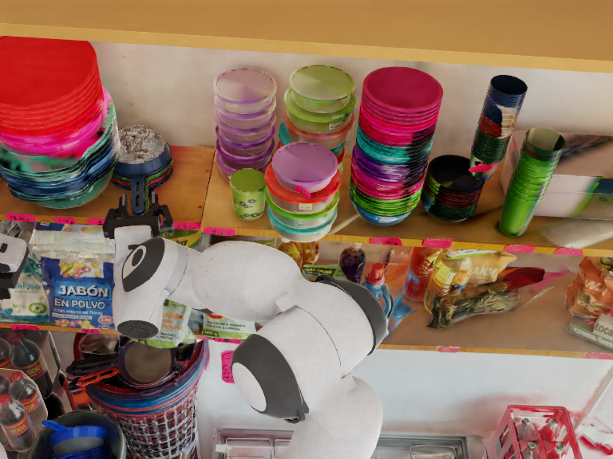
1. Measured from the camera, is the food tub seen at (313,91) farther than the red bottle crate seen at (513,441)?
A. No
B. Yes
A.
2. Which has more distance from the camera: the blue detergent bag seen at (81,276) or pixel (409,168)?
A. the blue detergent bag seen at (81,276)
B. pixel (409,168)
A.
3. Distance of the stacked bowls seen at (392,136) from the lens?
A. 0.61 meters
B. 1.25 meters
B.
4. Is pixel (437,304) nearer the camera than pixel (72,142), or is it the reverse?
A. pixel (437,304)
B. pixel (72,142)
B.
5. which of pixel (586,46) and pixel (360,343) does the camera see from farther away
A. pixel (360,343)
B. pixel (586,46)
B.
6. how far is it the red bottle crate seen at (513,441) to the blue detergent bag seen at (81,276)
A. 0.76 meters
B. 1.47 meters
B.
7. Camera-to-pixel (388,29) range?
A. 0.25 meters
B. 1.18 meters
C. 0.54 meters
B.
